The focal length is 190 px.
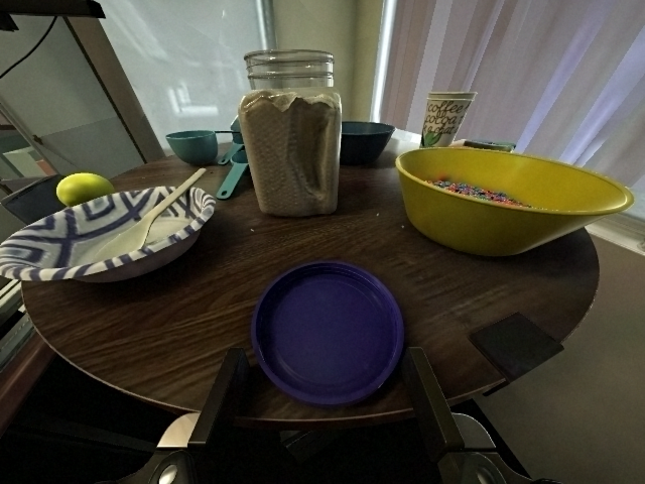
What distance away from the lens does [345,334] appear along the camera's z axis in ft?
0.413

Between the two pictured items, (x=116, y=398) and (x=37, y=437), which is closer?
(x=37, y=437)

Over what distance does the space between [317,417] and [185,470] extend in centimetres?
5.5

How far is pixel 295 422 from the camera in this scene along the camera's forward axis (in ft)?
0.316

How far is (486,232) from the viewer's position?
0.153 metres

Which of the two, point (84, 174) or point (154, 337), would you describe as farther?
point (84, 174)

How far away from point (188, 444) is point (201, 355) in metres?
0.057

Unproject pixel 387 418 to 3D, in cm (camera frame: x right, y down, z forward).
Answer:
(3.5, 9.5, 10.4)

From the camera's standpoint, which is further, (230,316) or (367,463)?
(367,463)

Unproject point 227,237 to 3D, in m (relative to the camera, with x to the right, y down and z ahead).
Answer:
(-0.105, -0.005, 0.214)

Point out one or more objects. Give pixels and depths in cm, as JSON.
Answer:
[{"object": "large teal measuring cup", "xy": [192, 145], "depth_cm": 38.0}, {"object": "large jar", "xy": [279, 94], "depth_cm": 16.8}, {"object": "wooden spoon", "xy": [131, 244], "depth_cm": 19.1}, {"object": "yellow bowl", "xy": [479, 226], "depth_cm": 15.1}]

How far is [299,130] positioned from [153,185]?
0.307 m

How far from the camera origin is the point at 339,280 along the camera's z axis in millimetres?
162

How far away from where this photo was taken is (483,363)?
0.375ft

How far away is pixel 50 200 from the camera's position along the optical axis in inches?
41.75

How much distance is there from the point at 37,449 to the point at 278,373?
5.280 ft

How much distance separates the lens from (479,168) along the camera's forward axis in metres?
0.252

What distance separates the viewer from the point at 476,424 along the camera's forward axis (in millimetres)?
76
